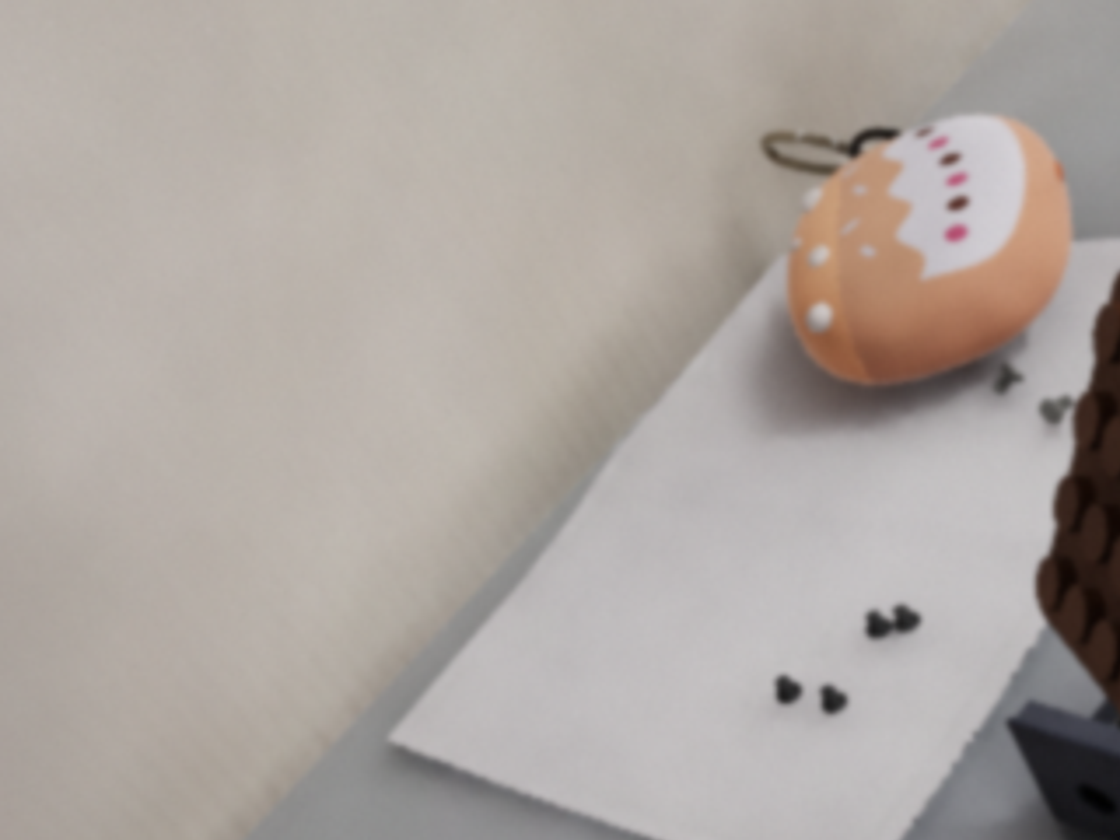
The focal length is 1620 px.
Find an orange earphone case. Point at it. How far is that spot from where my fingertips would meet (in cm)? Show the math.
Where the fingertips would meet: pixel (376, 353), depth ≈ 10.1 cm
Orange earphone case: pixel (971, 278), depth ≈ 33.1 cm
Forward = object depth - fingertip depth = 33.1 - 10.1 = 23.0 cm
Right of the fingertips ≈ 12.0 cm
Down from the fingertips ≈ -5.3 cm
Straight-line distance = sqrt(forward^2 + right^2 + down^2) = sqrt(23.0^2 + 12.0^2 + (-5.3)^2) = 26.5 cm
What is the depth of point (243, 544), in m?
0.385
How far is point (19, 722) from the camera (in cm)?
36.6
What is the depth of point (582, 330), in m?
0.424
